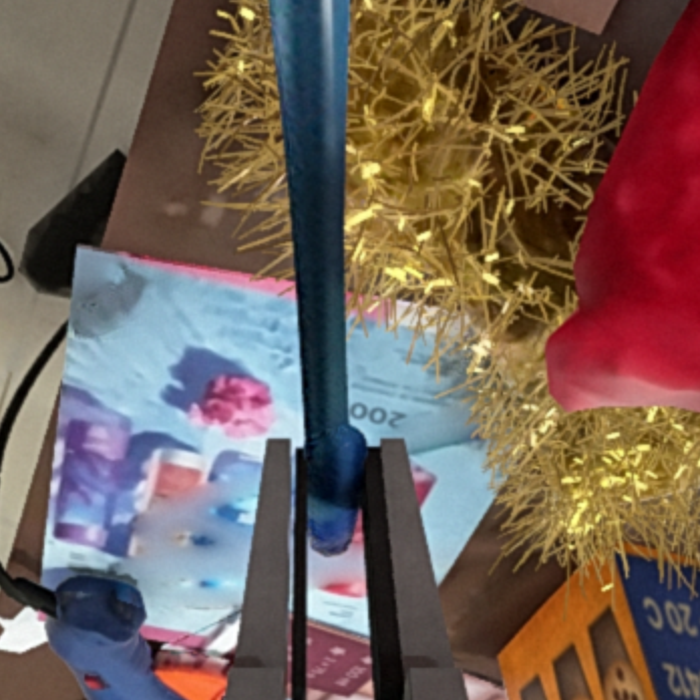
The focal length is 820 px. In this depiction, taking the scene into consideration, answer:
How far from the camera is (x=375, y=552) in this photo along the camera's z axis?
0.12 m

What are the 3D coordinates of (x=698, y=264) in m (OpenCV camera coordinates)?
(0.061, -0.015, 0.148)

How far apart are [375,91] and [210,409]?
13.9cm

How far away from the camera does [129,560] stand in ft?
1.11

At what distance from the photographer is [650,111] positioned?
0.14 m

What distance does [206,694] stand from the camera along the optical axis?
0.39m

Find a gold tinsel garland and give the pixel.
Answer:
(477,121)

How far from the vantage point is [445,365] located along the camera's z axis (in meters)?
0.28

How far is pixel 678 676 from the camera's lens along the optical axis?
0.987 ft

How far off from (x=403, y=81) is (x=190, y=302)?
0.10 m

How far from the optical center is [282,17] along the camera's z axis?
0.09 m

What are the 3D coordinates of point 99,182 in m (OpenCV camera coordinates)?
(-0.289, -0.192, 0.930)

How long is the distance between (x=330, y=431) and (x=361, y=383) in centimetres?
15.1

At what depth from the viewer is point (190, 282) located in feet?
0.83

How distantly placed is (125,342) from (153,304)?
19 mm

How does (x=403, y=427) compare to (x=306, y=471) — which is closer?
(x=306, y=471)

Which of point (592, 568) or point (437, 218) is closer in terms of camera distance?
point (437, 218)

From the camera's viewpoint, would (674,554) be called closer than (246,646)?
No
